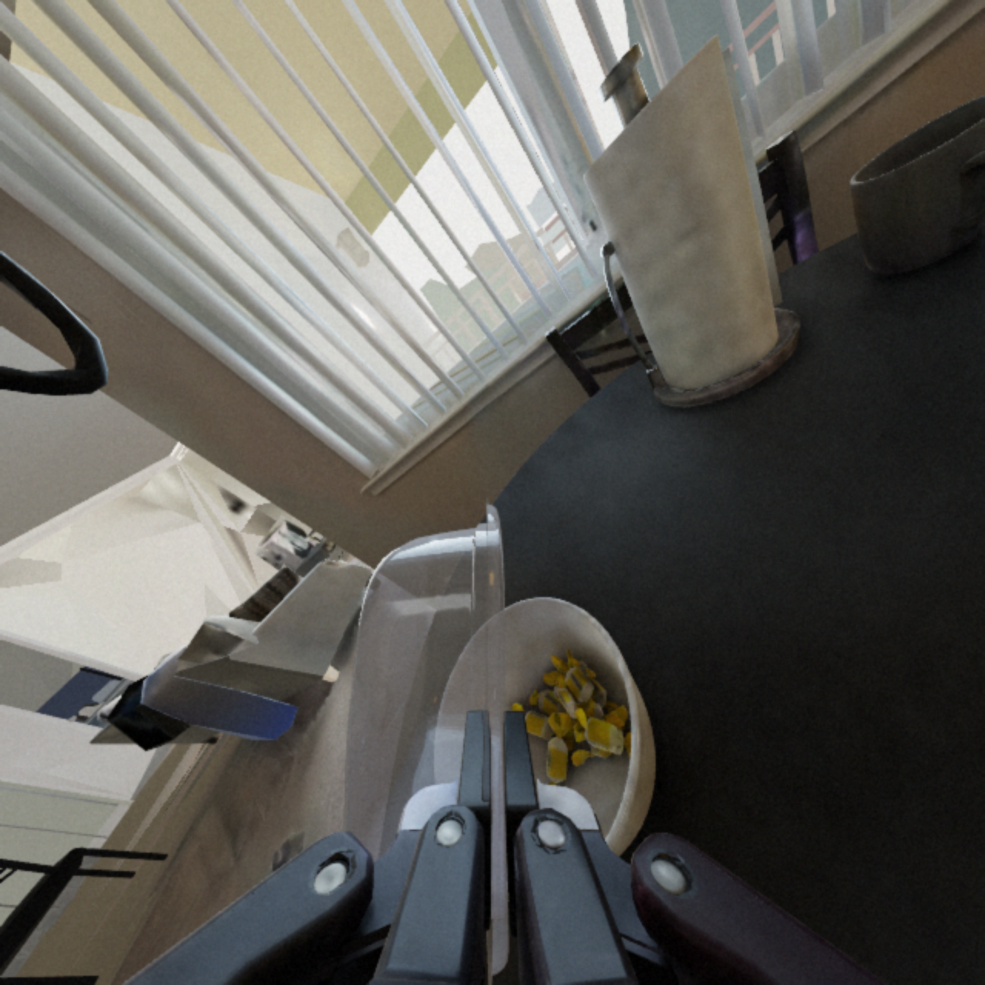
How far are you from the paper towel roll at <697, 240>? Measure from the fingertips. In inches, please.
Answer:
17.3 in
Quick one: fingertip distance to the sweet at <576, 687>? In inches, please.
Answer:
6.5 in
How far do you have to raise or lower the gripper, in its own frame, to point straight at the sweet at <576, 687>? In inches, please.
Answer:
down 2.0 in
